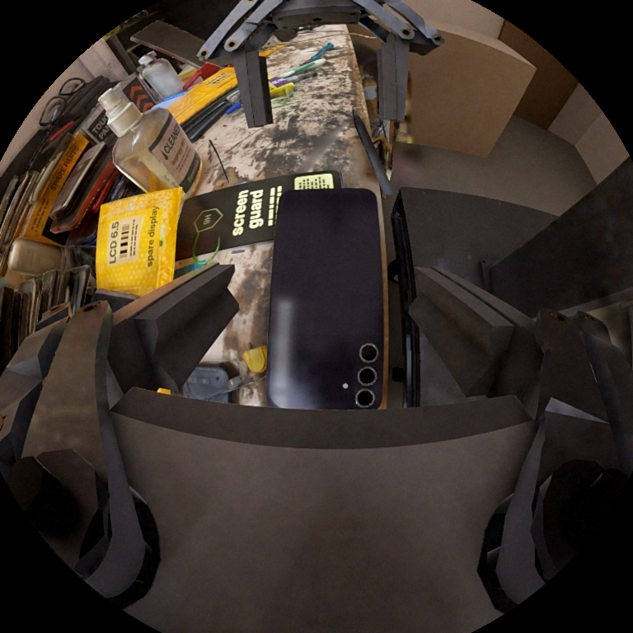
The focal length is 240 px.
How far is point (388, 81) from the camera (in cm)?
9.2
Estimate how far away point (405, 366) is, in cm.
55.5
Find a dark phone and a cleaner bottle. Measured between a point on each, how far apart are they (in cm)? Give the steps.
Dark phone: pixel (345, 303), depth ≈ 15.0 cm
Cleaner bottle: pixel (150, 155), depth ≈ 12.9 cm
Difference across the image ≈ 19.0 cm
Depth difference = 15.0 - 12.9 = 2.1 cm
Straight-line distance = √(difference across the image² + depth difference²) = √(19.0² + 2.1²) = 19.1 cm
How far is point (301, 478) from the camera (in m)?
0.016
